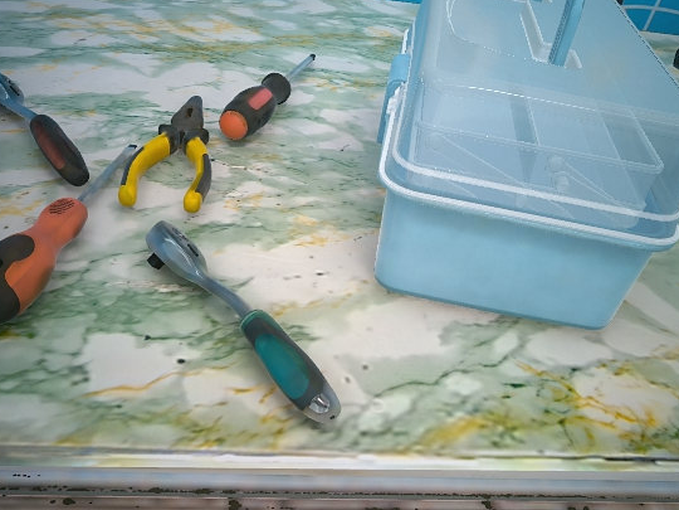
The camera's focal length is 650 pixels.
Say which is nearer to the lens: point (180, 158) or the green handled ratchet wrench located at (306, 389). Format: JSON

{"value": "green handled ratchet wrench located at (306, 389)"}

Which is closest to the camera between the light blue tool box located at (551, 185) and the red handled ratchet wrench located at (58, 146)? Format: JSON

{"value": "light blue tool box"}

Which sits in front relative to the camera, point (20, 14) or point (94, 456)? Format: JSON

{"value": "point (94, 456)"}

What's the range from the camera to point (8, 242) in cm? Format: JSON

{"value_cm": 31.6}

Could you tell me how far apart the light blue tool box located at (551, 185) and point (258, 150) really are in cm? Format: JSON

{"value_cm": 24.1}

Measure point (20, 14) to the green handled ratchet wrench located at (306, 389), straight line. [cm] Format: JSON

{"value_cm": 54.6}

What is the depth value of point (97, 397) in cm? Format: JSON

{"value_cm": 28.7}

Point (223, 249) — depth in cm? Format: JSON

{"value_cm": 38.4}

